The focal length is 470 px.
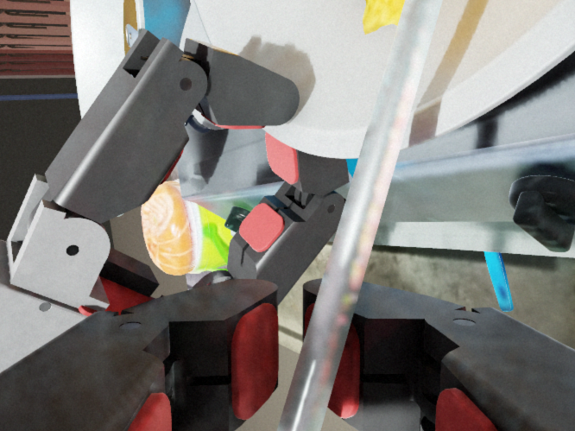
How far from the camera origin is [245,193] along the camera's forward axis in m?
0.557

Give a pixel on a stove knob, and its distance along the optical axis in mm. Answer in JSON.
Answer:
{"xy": [549, 202], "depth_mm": 263}

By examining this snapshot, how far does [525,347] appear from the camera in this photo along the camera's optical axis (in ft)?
0.379

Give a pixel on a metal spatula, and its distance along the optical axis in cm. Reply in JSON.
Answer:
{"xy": [325, 313], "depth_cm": 13.6}

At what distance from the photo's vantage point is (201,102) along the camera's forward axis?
235 millimetres

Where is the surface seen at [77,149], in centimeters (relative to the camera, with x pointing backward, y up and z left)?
(-21.5, 3.1, 9.9)

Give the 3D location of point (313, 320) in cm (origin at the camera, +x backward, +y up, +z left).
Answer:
(-13.8, -3.1, -0.8)

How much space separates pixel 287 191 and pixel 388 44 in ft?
0.382

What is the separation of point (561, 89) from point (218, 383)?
200 millimetres

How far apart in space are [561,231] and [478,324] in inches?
6.93

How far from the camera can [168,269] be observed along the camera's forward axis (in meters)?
1.078

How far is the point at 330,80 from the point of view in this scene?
0.832 ft

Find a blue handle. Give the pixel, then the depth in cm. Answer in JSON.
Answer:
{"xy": [499, 277], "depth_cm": 60.6}

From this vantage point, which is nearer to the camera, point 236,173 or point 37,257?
point 37,257

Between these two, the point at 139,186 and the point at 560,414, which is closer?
the point at 560,414

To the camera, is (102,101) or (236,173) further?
(236,173)

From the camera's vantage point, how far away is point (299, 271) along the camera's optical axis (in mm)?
304

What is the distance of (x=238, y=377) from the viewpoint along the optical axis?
0.142 metres

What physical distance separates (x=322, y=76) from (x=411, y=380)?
0.573 feet

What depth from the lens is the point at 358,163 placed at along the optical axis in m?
0.140
